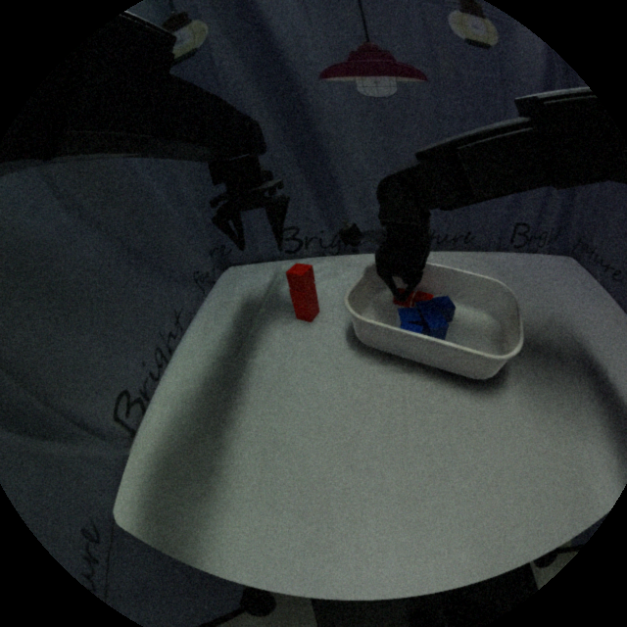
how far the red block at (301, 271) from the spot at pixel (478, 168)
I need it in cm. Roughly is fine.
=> 28cm.
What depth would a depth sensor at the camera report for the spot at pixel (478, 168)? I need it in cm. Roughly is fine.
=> 18cm.
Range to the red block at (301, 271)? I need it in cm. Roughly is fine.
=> 37cm.
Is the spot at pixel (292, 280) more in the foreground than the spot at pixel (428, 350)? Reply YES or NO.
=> NO.
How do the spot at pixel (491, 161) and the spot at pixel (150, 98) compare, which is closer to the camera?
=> The spot at pixel (150, 98).
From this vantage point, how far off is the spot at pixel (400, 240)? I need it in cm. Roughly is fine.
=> 30cm.
